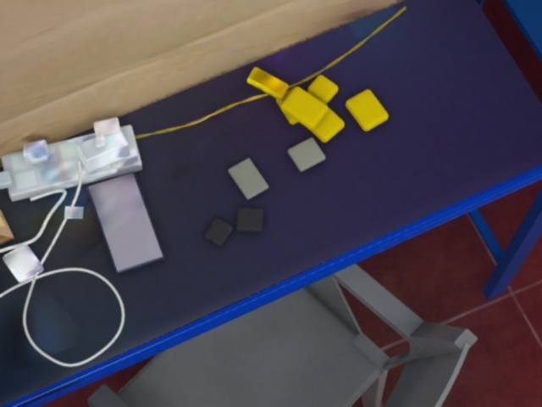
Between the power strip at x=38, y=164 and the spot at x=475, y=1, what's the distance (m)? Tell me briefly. About 0.85 m, straight-line.
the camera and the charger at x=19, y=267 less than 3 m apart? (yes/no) Yes.
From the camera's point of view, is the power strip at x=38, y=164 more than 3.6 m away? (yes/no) No.
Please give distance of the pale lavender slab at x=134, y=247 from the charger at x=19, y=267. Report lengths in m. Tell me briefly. ~0.19 m
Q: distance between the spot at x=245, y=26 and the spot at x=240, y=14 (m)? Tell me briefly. approx 0.05 m
